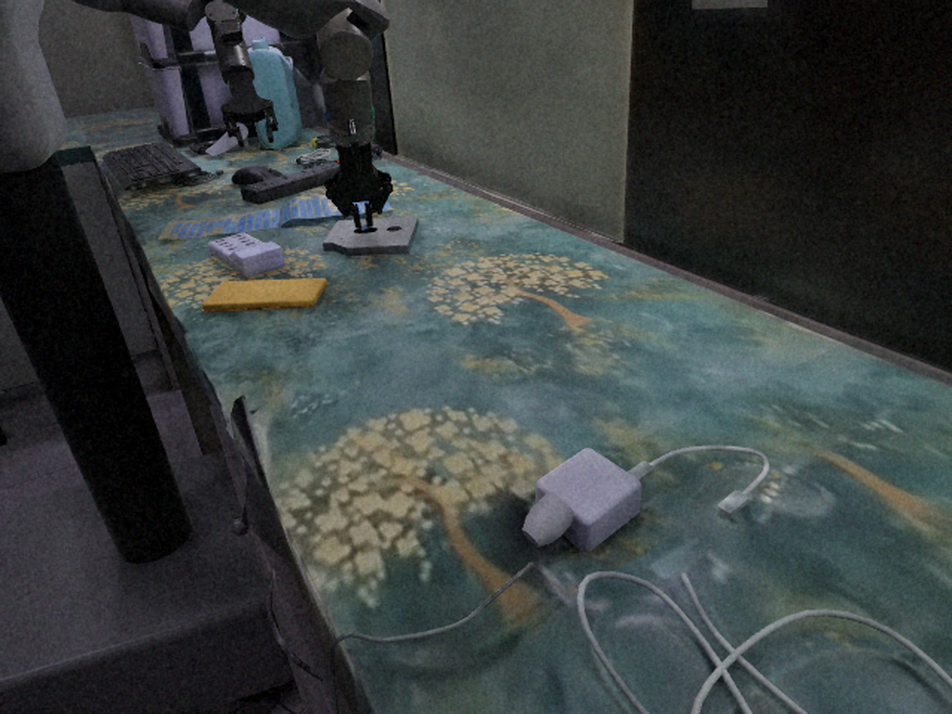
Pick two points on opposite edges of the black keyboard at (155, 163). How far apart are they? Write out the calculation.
Actual span: about 15.6 cm
Edge pixels: (113, 172), (187, 158)
Span in pixels = sqrt((187 - 113)^2 + (172 - 158)^2) = 75 px
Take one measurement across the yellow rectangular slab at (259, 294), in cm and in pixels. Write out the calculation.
Actual span: about 13.9 cm
Edge pixels: (208, 297), (322, 292)
Span in pixels = sqrt((322 - 208)^2 + (297 - 292)^2) = 114 px
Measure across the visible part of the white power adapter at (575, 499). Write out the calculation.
Actual span: about 5.7 cm
Edge pixels: (552, 470), (605, 538)
Span in pixels = sqrt((605 - 552)^2 + (538 - 470)^2) = 86 px
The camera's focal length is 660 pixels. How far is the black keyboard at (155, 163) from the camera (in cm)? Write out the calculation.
Depth = focal length * actual span / span in pixels = 660 * 15.6 / 75 = 137.3 cm
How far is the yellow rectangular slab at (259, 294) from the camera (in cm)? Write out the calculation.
Depth = focal length * actual span / span in pixels = 660 * 13.9 / 114 = 80.5 cm
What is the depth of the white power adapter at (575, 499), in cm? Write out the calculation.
Depth = focal length * actual span / span in pixels = 660 * 5.7 / 86 = 43.7 cm
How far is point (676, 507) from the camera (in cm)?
45.7
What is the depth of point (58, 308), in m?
0.929
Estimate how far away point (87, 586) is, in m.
1.124
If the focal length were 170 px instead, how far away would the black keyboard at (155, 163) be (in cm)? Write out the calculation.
Depth = focal length * actual span / span in pixels = 170 * 15.6 / 75 = 35.4 cm
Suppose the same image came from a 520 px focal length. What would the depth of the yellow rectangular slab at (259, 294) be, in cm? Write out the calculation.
Depth = focal length * actual span / span in pixels = 520 * 13.9 / 114 = 63.4 cm
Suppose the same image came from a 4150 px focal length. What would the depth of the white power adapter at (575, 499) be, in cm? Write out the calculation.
Depth = focal length * actual span / span in pixels = 4150 * 5.7 / 86 = 275.1 cm
